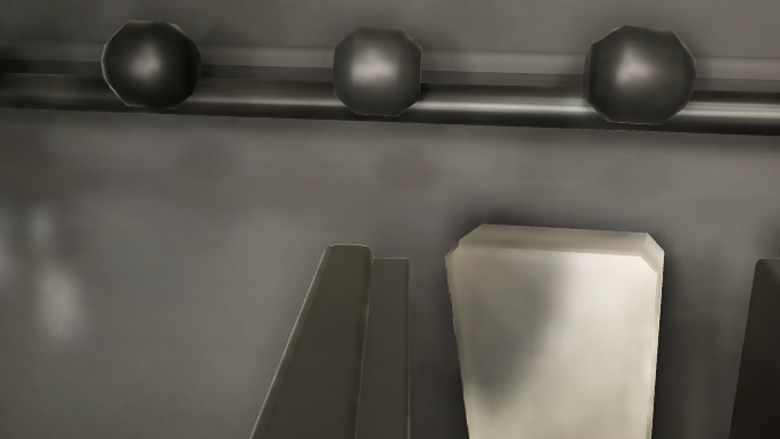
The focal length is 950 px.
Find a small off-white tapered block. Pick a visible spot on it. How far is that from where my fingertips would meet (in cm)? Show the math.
Where the fingertips would meet: at (573, 370), depth ≈ 8.4 cm
Small off-white tapered block: at (534, 341), depth ≈ 9.7 cm
Forward = object depth - fingertip depth = 9.7 - 8.4 = 1.3 cm
Right of the fingertips ≈ -0.2 cm
Down from the fingertips ≈ -0.1 cm
Total distance = √(forward² + right² + down²) = √(1.3² + (-0.2)² + (-0.1)²) = 1.3 cm
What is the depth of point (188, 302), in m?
0.123
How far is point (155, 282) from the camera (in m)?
0.124
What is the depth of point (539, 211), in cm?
10.8
